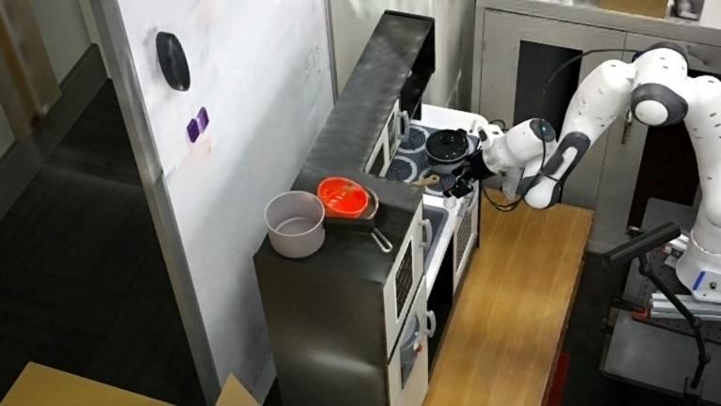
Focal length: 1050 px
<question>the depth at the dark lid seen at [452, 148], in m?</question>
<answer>~2.87m</answer>
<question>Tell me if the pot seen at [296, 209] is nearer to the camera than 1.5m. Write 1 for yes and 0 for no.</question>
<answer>0</answer>
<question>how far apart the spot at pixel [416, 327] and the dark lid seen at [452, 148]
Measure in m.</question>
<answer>~0.57m</answer>
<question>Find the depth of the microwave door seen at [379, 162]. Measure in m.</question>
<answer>~2.57m</answer>
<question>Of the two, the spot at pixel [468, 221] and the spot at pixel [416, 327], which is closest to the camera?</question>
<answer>the spot at pixel [416, 327]</answer>
